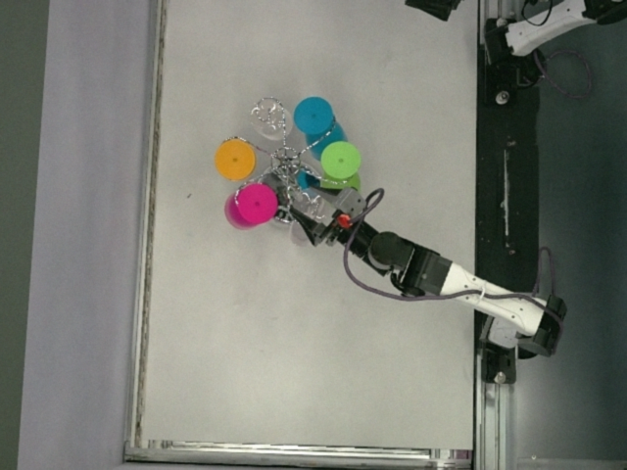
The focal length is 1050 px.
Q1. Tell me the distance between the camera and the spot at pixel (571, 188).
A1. 7.6 feet

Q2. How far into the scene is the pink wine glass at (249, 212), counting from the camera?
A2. 6.5 feet

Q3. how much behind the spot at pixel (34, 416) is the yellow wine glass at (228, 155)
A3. 1.8 feet

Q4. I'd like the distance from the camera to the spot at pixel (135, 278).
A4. 7.6 feet

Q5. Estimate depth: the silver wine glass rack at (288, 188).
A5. 6.6 feet

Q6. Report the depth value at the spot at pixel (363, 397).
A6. 7.4 feet

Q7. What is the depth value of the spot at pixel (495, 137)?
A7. 7.7 feet

